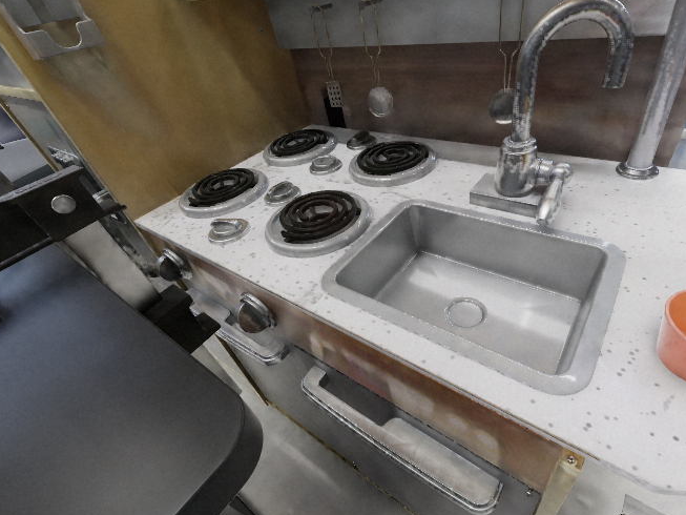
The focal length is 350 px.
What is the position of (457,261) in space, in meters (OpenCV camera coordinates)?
(0.152, 0.005, 0.439)

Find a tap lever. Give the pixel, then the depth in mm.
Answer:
[554, 196], 329 mm

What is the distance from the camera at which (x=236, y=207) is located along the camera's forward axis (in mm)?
528

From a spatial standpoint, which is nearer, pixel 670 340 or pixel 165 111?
pixel 670 340

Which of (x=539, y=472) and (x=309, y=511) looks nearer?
(x=539, y=472)

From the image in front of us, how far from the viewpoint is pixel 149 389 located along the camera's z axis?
0.134 m

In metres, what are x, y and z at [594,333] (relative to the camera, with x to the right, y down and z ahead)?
(0.194, 0.059, 0.247)

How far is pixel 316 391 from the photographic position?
0.419 m

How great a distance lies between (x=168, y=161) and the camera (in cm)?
58.5

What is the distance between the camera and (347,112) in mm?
679

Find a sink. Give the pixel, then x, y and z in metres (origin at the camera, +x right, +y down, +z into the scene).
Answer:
(420, 251), at (0.112, -0.007, 0.472)

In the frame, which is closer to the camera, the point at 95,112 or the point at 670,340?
the point at 670,340

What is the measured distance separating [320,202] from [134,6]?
352 mm

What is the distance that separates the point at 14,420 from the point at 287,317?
268 millimetres

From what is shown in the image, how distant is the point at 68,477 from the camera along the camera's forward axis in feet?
0.380

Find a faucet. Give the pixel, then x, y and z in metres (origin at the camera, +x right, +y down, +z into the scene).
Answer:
[620,41], at (0.243, -0.187, 0.277)

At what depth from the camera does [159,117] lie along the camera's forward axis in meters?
0.558

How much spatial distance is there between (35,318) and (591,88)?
541 millimetres

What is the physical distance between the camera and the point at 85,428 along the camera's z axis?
12.8 cm

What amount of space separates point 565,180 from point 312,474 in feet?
2.438
